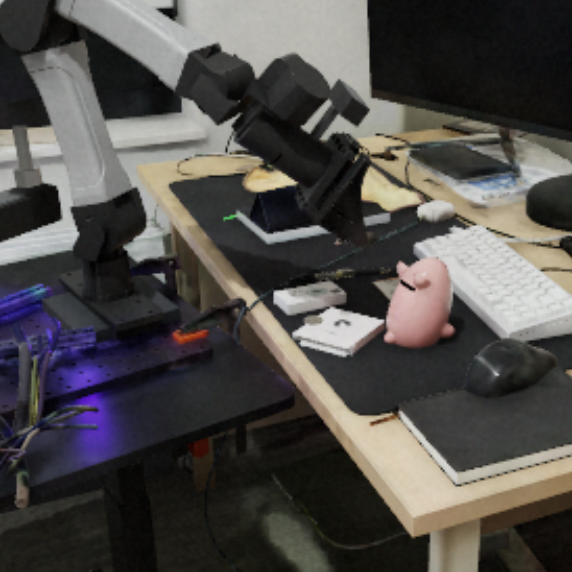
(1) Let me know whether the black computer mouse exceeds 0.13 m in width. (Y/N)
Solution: N
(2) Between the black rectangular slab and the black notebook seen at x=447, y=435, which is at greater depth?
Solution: The black rectangular slab
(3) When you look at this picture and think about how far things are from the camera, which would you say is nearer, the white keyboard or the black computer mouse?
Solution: The black computer mouse
